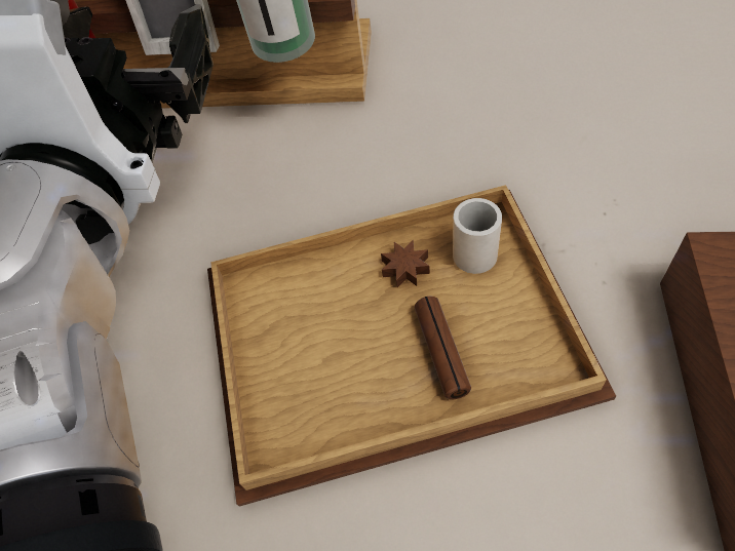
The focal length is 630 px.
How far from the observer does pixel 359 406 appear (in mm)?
299

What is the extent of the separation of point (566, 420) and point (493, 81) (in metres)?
0.239

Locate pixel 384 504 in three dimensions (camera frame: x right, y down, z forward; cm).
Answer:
(0.8, 10.1, 27.8)

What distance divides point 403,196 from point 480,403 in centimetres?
13.8

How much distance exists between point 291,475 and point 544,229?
190 millimetres

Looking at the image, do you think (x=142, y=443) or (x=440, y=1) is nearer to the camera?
(x=142, y=443)

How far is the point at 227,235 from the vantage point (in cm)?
37.2

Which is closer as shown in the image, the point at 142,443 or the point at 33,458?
the point at 33,458

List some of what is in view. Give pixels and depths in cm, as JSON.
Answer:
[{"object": "star", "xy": [401, 269], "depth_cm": 33.1}, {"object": "dark brown cylinder", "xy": [438, 323], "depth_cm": 30.5}, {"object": "cup", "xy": [476, 221], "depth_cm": 33.0}]

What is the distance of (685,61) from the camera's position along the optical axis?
41.5cm

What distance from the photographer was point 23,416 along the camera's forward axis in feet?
0.588

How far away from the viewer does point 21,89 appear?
8.57 inches

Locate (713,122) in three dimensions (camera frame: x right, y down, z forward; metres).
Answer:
(0.212, -0.094, 0.382)

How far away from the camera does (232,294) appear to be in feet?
1.123

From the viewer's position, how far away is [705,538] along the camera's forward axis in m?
0.257

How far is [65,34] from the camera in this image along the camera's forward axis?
31.4 centimetres

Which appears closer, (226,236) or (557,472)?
(557,472)

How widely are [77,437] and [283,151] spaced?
263mm
